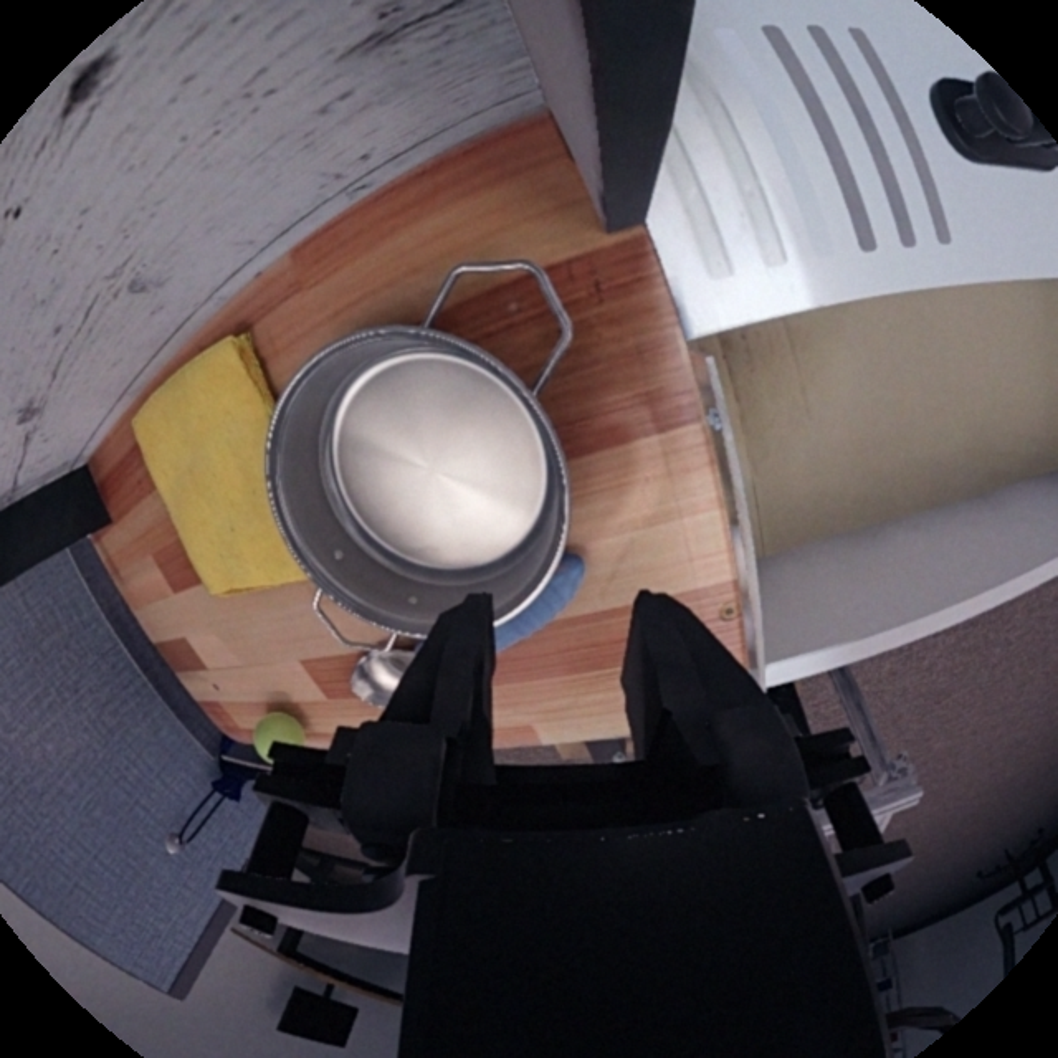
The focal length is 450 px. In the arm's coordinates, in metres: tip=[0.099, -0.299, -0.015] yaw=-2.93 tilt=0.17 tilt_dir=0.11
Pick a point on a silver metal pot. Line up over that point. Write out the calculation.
Silver metal pot: at (371, 505)
Spot straight below the gripper: (580, 511)
Gap right in the image ≈ -0.078 m
Gap up in the image ≈ -0.003 m
Image right, in the arm's axes = (cos(yaw), sin(yaw)) = (cos(-2.93), sin(-2.93)) = (-0.978, -0.210)
Image up, in the arm's axes = (-sin(yaw), cos(yaw)) = (0.210, -0.978)
Move = gap right × image right + gap up × image up = -0.078 × (-0.978, -0.210) + (-0.003) × (0.210, -0.978) = (0.076, 0.019) m
Target = tip + move = (0.099, -0.299) + (0.076, 0.019) = (0.175, -0.280) m
Length of the move = √(0.076² + 0.019²) = 0.078 m
Already lined up (within 0.02 m)? 0.078 ≥ 0.02, so no
